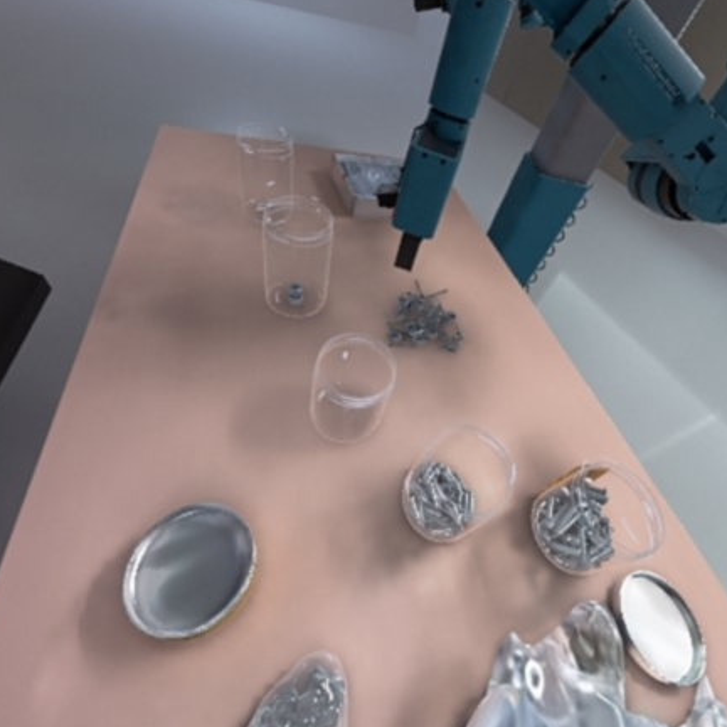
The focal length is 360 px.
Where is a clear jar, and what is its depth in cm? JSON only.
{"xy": [465, 448], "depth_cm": 37.2}
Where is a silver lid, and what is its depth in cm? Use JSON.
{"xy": [653, 635], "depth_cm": 34.1}
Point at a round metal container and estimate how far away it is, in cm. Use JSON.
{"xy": [206, 557], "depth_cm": 27.7}
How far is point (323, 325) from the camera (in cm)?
49.9
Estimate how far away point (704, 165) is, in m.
0.336
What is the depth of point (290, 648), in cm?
27.6
